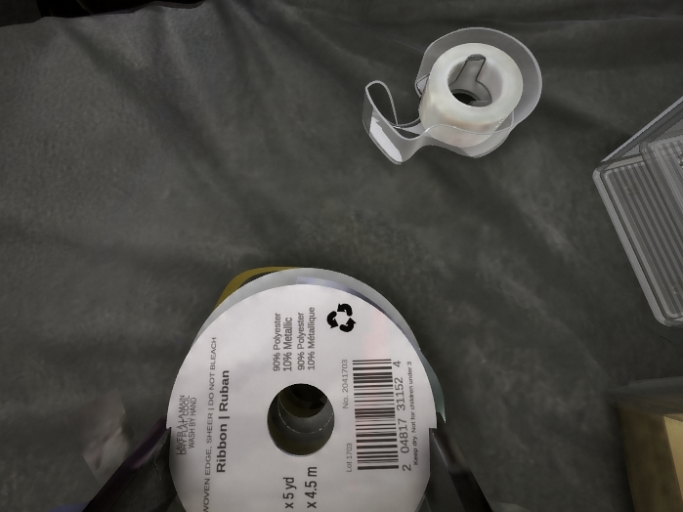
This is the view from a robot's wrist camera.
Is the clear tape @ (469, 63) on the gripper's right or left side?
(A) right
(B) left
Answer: (A) right
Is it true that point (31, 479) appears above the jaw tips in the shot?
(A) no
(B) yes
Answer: (A) no
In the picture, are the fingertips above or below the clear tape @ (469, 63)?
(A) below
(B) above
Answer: (A) below
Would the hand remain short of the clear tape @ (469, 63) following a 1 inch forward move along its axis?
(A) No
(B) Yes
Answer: (B) Yes
